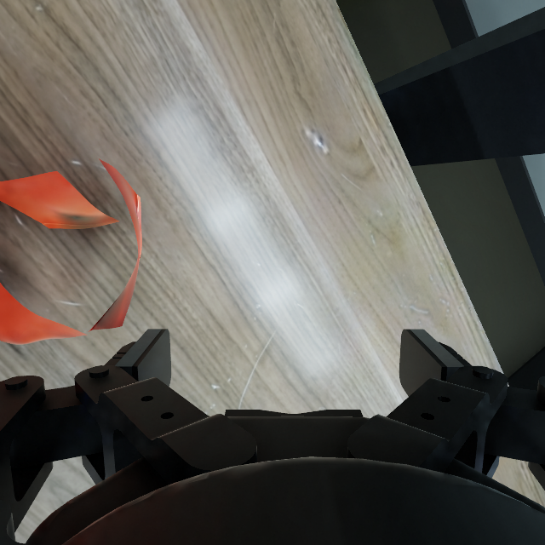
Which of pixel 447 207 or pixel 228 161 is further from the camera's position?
pixel 447 207

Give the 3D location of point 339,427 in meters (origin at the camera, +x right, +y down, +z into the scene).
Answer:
(0.014, 0.032, 0.088)

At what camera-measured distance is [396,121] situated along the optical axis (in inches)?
28.95

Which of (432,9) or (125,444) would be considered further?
(432,9)

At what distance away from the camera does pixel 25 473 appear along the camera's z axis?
10.3 centimetres

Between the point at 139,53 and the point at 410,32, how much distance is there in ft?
4.085

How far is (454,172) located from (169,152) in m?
1.318

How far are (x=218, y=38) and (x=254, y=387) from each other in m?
0.268

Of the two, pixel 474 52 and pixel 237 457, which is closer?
pixel 237 457

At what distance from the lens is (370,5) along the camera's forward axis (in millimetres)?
1220

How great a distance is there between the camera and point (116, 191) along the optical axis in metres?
0.296

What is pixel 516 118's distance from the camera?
530 millimetres

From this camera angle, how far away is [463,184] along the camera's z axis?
1426 millimetres

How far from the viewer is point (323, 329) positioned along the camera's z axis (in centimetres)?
36.5

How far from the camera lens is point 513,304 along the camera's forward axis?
158.8 centimetres

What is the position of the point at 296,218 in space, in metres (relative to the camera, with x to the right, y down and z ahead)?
(0.019, -0.043, 0.340)

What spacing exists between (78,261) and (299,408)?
0.217 meters
